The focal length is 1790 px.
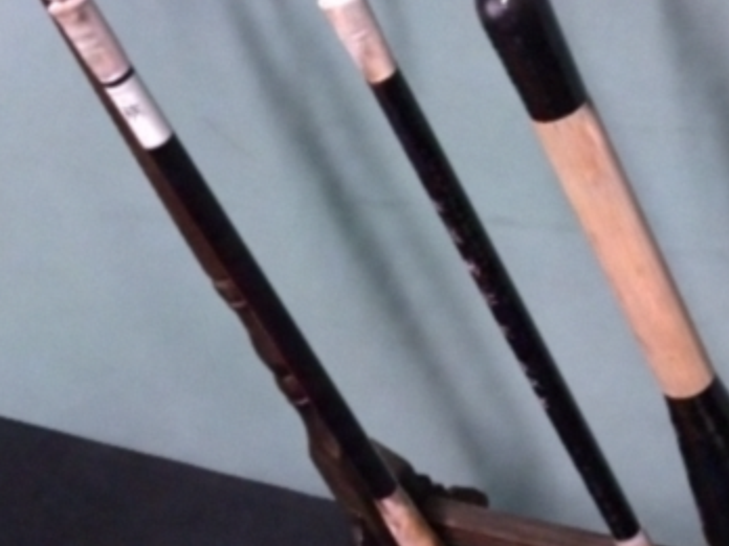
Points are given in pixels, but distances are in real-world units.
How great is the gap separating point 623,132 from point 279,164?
0.466 feet

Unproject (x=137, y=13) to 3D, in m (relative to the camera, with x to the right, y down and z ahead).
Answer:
(-0.071, -0.082, 0.557)

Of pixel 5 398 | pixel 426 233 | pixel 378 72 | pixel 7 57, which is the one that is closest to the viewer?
pixel 378 72

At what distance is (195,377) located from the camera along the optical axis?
73.1 cm

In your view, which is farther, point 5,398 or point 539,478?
point 5,398

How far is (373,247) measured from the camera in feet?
1.906

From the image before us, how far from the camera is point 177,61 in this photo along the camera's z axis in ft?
1.853

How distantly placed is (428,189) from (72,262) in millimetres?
344

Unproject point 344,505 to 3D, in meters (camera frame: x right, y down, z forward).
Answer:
(-0.006, 0.073, 0.562)

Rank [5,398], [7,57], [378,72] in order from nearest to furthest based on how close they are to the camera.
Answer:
[378,72], [7,57], [5,398]

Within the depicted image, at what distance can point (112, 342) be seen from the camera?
2.468 ft

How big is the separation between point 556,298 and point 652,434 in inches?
2.38

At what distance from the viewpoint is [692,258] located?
493mm

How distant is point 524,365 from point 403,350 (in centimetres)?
19.0

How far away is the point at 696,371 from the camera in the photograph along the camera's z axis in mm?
402

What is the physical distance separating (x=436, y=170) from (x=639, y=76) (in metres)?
0.081

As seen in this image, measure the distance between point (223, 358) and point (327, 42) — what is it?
22.0 centimetres

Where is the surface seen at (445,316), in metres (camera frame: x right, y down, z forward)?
(0.026, 0.014, 0.588)

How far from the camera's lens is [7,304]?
0.786 metres

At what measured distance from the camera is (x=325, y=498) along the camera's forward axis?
74.5cm

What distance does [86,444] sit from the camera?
2.777ft

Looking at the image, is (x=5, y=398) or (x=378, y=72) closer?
(x=378, y=72)

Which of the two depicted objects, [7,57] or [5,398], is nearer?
[7,57]
